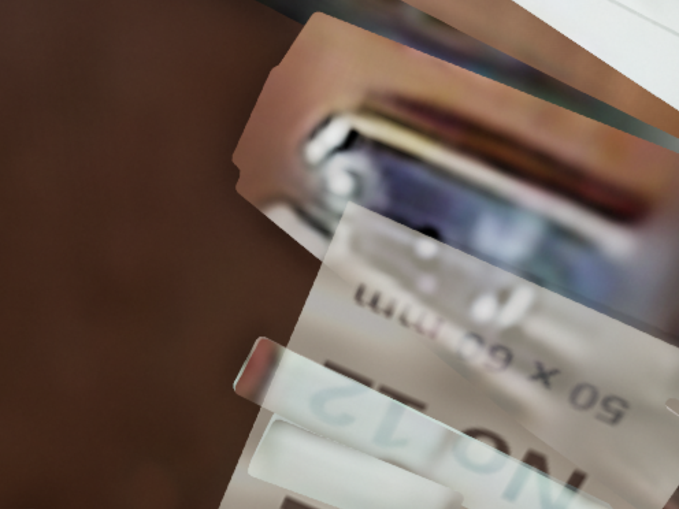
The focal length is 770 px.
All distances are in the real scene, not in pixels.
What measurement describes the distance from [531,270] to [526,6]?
0.036 m

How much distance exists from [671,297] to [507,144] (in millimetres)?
28

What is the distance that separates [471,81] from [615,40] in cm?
2.6

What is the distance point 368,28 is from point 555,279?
41mm

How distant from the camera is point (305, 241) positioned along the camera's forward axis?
92 mm

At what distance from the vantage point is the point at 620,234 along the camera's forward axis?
9.1 centimetres

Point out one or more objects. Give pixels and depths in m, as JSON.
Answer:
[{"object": "printed translucent plastic sleeve", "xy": [426, 371], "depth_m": 0.091}]

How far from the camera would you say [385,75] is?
8.9cm

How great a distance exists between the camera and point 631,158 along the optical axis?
3.54 inches

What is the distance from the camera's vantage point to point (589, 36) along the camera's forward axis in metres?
0.101

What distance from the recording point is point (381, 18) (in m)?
0.101

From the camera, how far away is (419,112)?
0.090 m

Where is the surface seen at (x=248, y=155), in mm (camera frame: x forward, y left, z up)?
(91, 11, 12)

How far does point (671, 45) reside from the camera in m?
0.102

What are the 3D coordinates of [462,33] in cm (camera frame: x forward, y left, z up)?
(10.1, -1.6, 2.9)
